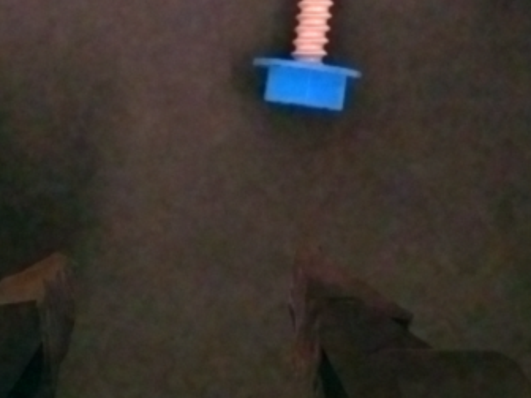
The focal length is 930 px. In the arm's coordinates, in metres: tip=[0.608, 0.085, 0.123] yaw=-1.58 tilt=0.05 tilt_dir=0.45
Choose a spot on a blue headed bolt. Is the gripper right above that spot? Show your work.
Blue headed bolt: pixel (321, 81)
Where the gripper would land: (200, 127)
Gap right in the picture ≈ 0.038 m
Gap up in the picture ≈ 0.024 m
Picture right, in the arm's axes = (cos(yaw), sin(yaw)) = (cos(-1.58), sin(-1.58)) = (-0.009, -1.000)
Picture up, in the arm's axes = (-sin(yaw), cos(yaw)) = (1.000, -0.009)
Move = gap right · picture right + gap up · picture up = 0.038 · (-0.009, -1.000) + 0.024 · (1.000, -0.009) = (0.024, -0.038) m
Goal = tip + move = (0.608, 0.085) + (0.024, -0.038) = (0.632, 0.047) m
Distance to move = √(0.024² + (-0.038)²) = 0.045 m
Lined up (within 0.02 m)? 0.045 ≥ 0.02, so no
